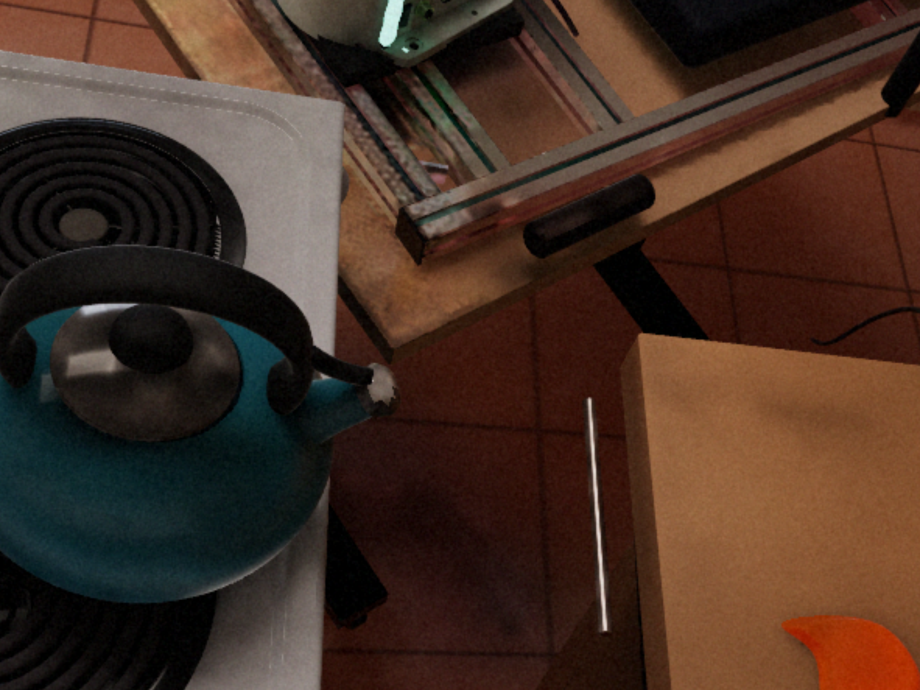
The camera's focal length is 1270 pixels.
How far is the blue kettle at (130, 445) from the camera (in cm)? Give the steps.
Actual size ≈ 19.7 cm
Edge pixels: (35, 576), (255, 274)
Apparent size = √((255 − 35)² + (576 − 274)²) = 374 px
Distance = focal length × actual size / apparent size = 1270 × 19.7 / 374 = 66.9 cm
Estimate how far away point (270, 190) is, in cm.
89.6
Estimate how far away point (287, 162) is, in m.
0.913
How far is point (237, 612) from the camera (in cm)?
73.9
